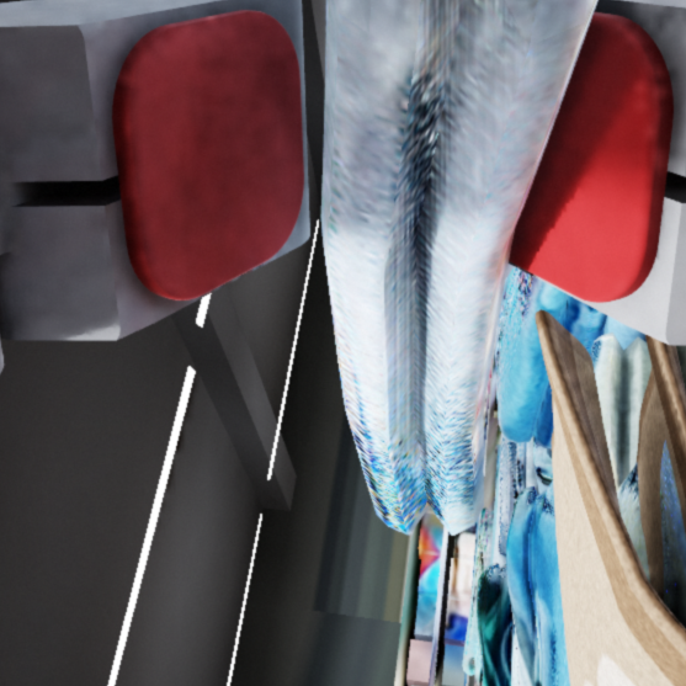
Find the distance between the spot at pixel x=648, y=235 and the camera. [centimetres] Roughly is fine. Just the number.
10
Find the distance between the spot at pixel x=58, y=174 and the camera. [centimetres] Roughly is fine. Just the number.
10
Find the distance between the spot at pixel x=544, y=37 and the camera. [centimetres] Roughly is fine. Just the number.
8
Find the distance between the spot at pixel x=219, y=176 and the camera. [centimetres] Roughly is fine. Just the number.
11
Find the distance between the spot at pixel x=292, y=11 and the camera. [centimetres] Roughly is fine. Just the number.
12
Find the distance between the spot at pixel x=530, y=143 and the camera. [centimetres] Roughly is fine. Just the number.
9
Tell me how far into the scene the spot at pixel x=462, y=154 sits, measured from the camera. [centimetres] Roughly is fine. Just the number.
10
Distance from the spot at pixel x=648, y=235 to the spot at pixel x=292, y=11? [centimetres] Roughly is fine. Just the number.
5
